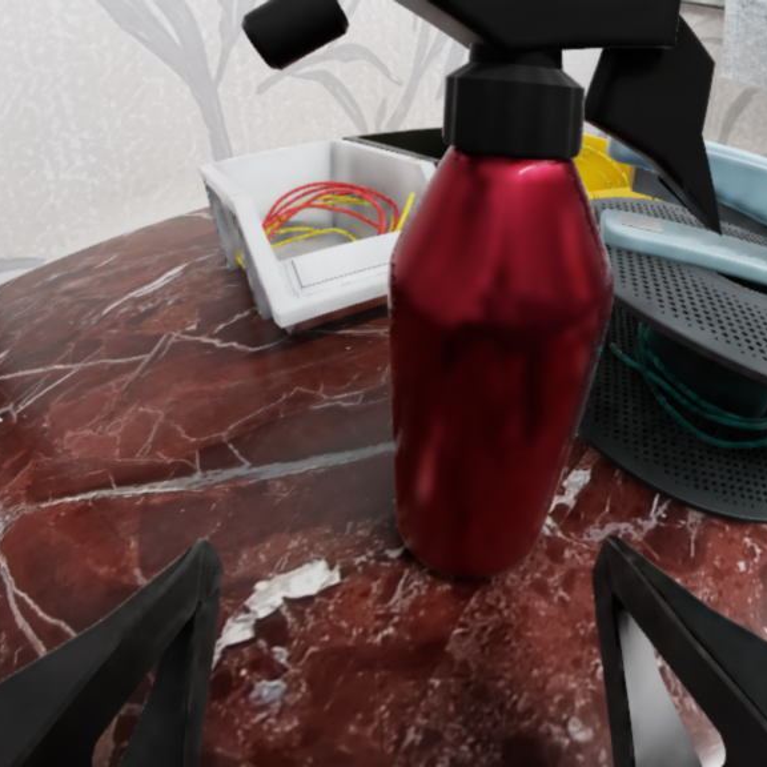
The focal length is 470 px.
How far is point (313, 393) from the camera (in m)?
0.216
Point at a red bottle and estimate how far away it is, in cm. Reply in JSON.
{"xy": [523, 304], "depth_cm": 7.8}
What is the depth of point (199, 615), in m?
0.089
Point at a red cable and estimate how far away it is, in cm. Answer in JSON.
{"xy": [382, 225], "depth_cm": 27.3}
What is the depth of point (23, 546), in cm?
14.2
